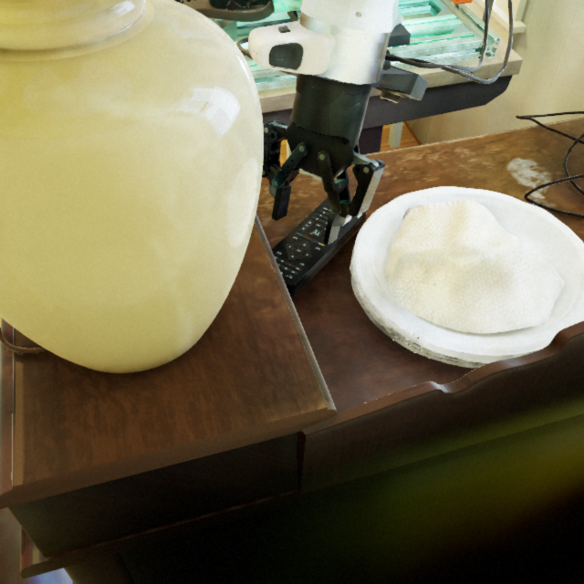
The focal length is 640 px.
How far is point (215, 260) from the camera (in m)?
0.402
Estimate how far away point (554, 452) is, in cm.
66.9
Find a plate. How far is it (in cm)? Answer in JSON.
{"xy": [436, 348], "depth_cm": 62.1}
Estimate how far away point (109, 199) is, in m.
0.325
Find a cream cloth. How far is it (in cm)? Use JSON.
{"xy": [457, 280], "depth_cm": 61.9}
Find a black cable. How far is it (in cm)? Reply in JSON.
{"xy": [565, 168], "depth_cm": 84.4}
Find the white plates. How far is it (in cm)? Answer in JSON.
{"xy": [448, 361], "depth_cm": 62.5}
